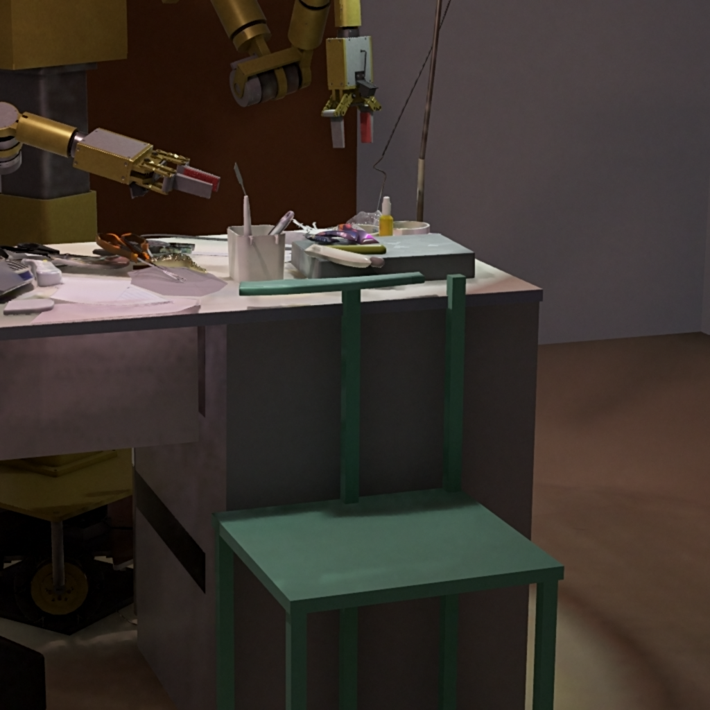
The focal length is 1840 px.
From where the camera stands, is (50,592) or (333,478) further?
(50,592)

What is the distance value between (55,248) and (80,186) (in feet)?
1.08

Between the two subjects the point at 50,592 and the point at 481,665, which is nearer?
the point at 481,665

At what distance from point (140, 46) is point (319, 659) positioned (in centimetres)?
258.5

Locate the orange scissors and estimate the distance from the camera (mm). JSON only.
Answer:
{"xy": [103, 242], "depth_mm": 2946}

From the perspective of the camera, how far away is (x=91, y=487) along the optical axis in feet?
11.19

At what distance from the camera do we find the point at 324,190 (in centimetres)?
531.6

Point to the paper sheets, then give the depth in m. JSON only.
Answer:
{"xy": [87, 290], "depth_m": 2.807}

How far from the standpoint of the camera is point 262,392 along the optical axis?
8.984 feet

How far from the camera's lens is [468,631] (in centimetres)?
296.3

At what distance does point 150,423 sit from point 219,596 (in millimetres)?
279

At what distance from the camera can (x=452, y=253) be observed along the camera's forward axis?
2.90 meters

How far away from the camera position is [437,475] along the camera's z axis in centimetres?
287.5

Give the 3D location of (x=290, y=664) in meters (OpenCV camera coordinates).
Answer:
(-0.085, 0.412, 2.444)

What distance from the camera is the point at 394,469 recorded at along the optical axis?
2846 millimetres

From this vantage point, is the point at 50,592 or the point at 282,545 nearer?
the point at 282,545

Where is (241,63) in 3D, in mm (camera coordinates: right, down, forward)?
(-217, -558, 3514)

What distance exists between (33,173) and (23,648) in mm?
878

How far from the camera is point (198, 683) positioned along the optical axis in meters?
2.99
